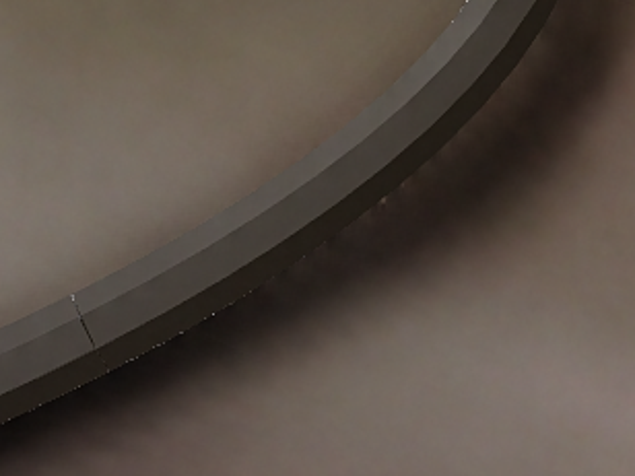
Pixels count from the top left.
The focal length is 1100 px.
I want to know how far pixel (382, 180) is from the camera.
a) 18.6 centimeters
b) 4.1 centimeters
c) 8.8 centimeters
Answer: a)
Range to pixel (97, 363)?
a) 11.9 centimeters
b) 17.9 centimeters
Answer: b)
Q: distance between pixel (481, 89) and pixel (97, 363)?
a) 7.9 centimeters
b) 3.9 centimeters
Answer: a)
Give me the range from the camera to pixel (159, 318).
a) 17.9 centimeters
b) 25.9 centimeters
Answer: a)
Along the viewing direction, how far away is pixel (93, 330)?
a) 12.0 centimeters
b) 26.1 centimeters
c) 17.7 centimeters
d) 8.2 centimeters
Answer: c)
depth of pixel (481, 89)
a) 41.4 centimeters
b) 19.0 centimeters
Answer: b)
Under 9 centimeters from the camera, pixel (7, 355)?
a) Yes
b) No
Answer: b)
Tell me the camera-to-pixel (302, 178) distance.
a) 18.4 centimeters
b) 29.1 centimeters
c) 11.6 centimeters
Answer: a)
